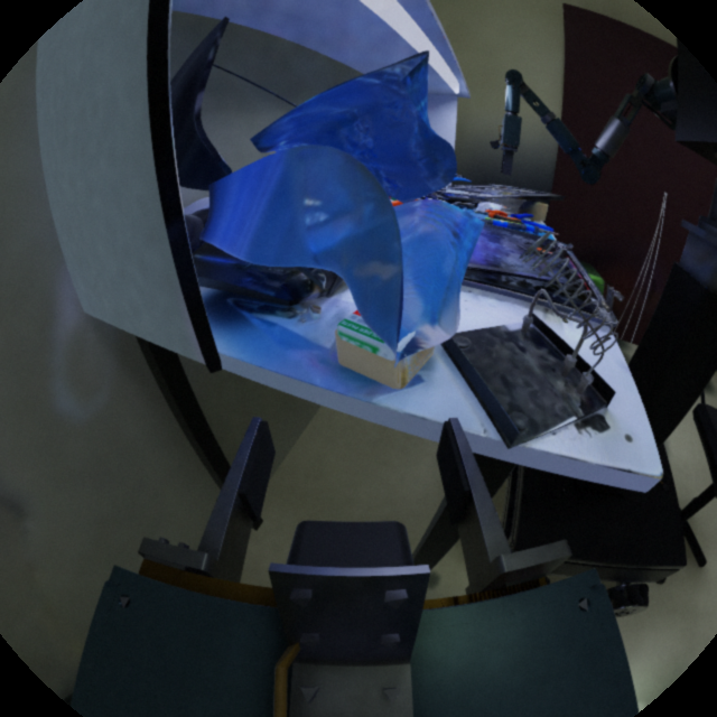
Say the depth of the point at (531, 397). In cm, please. 19.1 centimeters
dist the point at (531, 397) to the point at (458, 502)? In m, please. 0.120 meters
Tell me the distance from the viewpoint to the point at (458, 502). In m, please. 0.108 meters
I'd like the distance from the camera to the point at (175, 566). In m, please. 0.068 meters
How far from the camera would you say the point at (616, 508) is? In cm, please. 52.1 centimeters
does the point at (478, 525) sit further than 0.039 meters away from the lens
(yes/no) Yes
